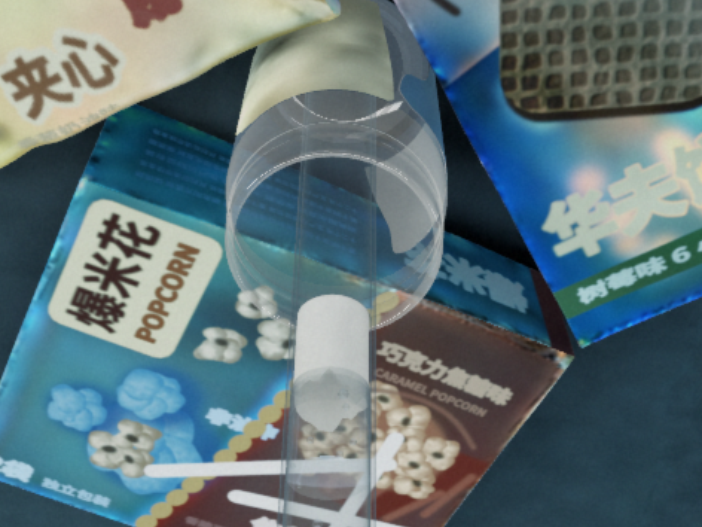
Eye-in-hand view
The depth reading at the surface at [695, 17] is 29.7 centimeters.
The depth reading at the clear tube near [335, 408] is 23.5 centimeters.
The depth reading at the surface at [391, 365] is 35.8 centimeters.
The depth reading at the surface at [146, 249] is 33.7 centimeters.
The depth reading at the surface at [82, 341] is 35.5 centimeters.
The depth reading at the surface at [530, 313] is 36.7 centimeters.
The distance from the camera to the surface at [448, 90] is 30.8 centimeters.
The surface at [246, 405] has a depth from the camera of 36.8 centimeters.
